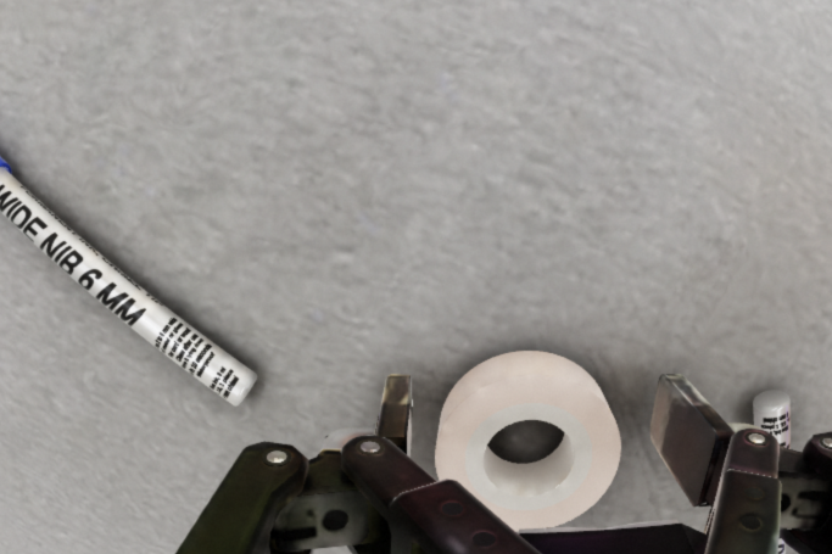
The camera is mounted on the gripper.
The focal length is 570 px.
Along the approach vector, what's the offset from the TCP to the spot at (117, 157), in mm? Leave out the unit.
17
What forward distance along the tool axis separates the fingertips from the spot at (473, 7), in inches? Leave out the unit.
0.4
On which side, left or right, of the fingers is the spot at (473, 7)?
left
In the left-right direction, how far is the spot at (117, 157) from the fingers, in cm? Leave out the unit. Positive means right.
-13.5
